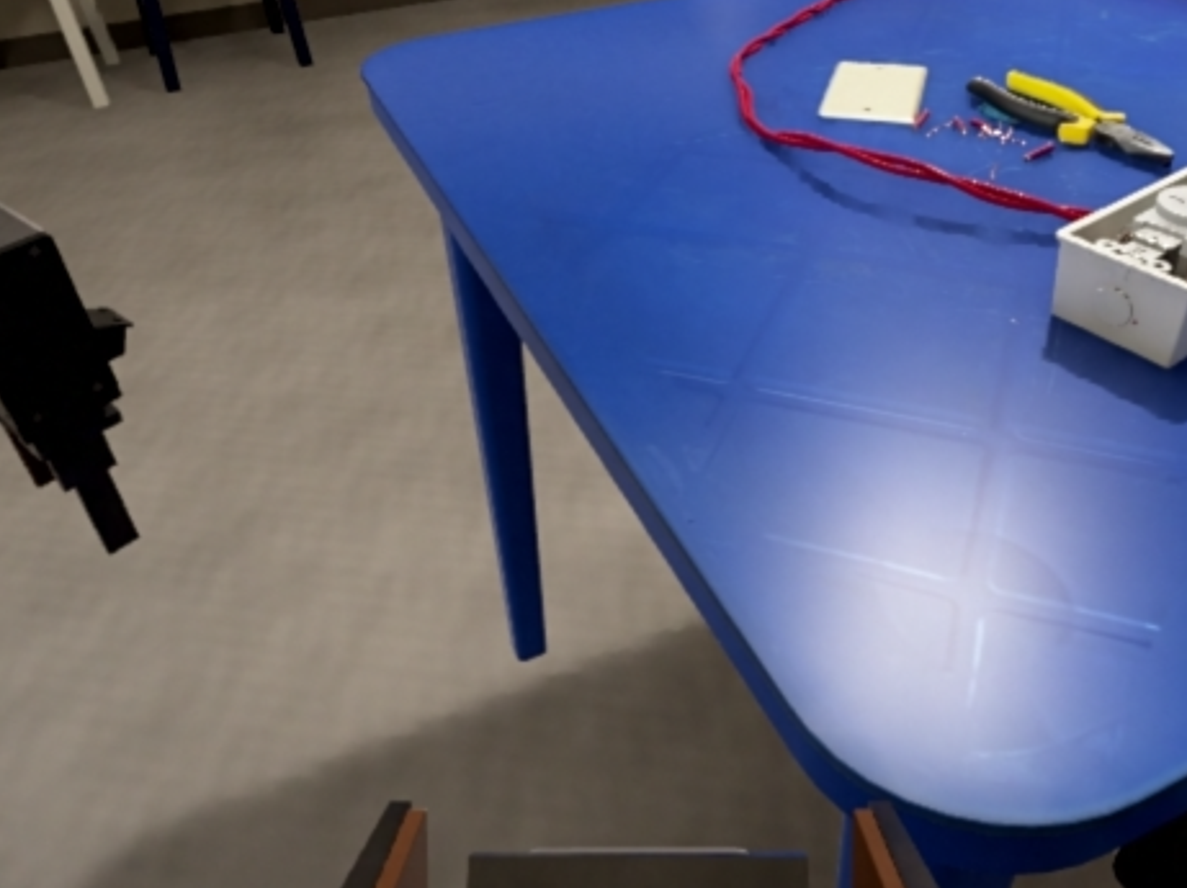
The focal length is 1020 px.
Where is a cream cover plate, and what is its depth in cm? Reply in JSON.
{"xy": [902, 88], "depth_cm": 74.7}
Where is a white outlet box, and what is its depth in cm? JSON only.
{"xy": [1175, 323], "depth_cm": 44.3}
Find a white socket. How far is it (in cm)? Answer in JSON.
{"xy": [1183, 227], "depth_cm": 46.2}
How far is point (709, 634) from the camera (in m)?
1.298
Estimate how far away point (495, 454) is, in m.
1.068
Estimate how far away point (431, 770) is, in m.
1.155
